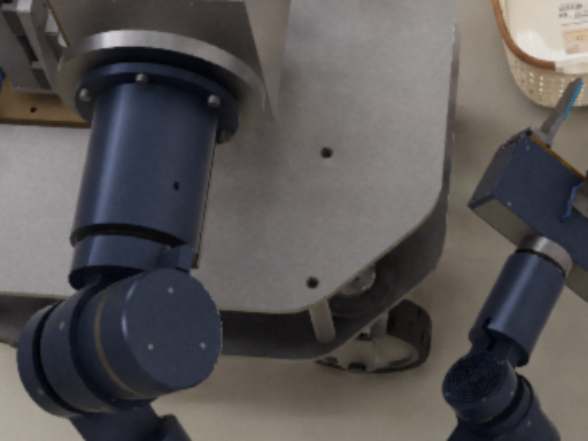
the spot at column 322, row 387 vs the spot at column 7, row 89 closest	The spot at column 7, row 89.
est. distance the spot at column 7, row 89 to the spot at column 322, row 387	0.5 m.
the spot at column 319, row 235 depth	1.5 m.
